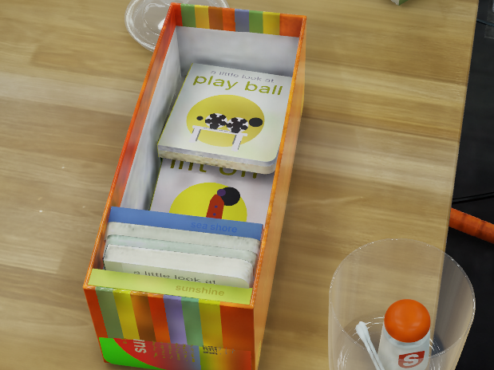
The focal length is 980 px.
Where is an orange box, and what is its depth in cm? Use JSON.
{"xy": [243, 38], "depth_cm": 77.5}
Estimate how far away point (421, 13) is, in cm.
89.4
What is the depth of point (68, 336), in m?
0.688
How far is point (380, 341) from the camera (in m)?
0.653
